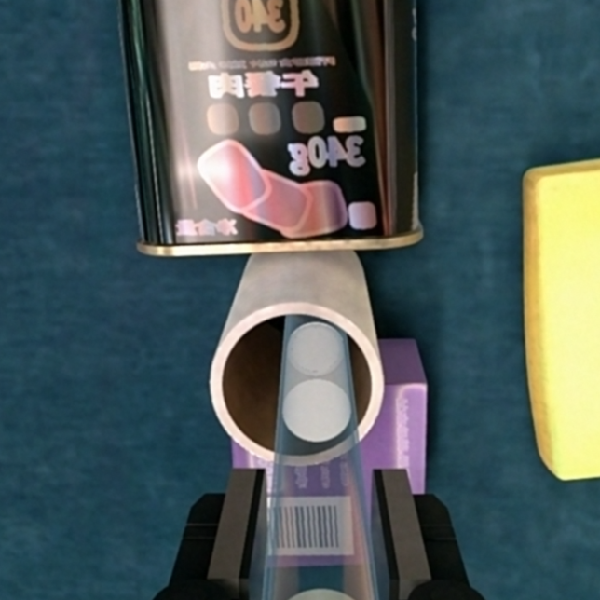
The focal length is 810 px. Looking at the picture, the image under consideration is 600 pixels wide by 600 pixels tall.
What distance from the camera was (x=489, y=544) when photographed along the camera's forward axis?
33.6 centimetres

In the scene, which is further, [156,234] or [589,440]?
[589,440]

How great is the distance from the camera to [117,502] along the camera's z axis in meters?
0.339

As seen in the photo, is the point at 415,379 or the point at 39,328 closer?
the point at 415,379

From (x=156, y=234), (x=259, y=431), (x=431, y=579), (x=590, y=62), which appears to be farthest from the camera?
(x=590, y=62)

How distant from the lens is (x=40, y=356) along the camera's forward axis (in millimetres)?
322

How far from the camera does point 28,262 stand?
0.311 metres

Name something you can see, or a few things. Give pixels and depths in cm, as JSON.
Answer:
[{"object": "black luncheon meat tin", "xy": [226, 107], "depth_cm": 24.4}]

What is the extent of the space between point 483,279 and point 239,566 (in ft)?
0.645

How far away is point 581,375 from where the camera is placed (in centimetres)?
27.6

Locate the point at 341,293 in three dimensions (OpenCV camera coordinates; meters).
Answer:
(0.012, -0.002, 0.228)

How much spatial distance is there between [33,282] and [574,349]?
0.658ft

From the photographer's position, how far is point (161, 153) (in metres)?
0.249

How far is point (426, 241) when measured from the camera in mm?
302

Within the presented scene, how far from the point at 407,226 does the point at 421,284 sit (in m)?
0.055

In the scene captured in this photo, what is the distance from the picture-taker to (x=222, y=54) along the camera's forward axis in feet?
0.786

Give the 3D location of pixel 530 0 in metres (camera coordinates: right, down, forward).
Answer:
(0.079, -0.103, 0.276)

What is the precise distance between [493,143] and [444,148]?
0.017m
